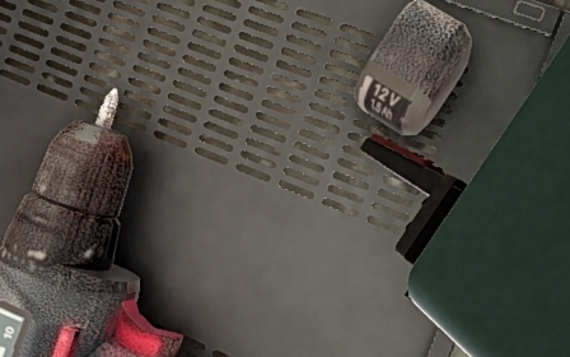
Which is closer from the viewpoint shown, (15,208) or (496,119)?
(496,119)

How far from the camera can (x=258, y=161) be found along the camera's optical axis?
35.1 centimetres

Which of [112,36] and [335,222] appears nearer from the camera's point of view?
[335,222]

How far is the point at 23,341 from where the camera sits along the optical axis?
0.312 meters

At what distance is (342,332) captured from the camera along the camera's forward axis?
0.332 metres

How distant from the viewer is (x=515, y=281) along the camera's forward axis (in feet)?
0.461

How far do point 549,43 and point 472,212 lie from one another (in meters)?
0.191

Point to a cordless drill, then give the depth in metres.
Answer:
[93,348], 0.315 metres

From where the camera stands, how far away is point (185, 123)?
0.361 m

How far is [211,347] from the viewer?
0.347 meters

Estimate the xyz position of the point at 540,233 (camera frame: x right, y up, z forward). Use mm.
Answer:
(54, -12, 142)

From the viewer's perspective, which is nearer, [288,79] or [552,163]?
[552,163]

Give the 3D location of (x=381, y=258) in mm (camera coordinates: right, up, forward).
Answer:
(47, -39, 331)

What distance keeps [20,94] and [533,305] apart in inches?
12.77

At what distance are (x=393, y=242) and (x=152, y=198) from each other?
128mm

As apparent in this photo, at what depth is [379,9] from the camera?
0.342 meters

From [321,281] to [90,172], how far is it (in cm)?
12.0

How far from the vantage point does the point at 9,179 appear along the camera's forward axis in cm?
38.2
